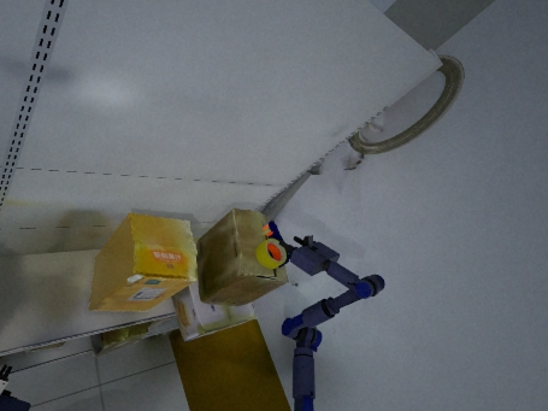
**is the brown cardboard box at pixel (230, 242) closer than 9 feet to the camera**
yes

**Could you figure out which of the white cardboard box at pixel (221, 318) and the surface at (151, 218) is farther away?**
the white cardboard box at pixel (221, 318)

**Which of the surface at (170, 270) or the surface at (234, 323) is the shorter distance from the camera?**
the surface at (170, 270)

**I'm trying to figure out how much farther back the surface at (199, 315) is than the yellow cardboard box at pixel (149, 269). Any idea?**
1 foot

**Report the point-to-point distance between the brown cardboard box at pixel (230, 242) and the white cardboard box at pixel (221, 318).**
1 foot

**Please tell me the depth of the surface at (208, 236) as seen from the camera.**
4 feet

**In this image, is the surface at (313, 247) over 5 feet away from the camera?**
no

